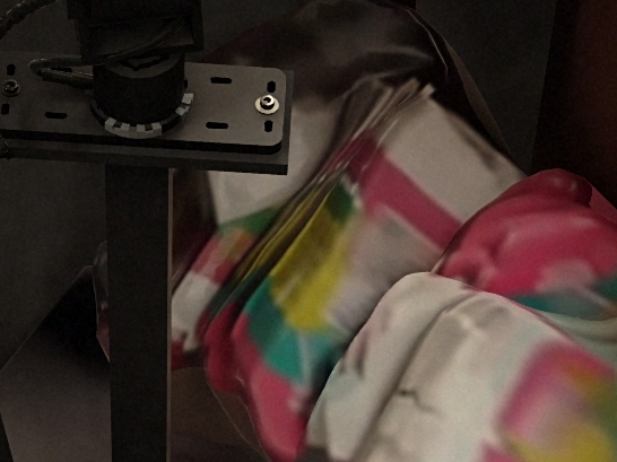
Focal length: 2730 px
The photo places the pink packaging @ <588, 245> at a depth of 2.4 m.
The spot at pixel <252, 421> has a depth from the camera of 2.3 m.
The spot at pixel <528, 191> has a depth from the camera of 2.4 m.
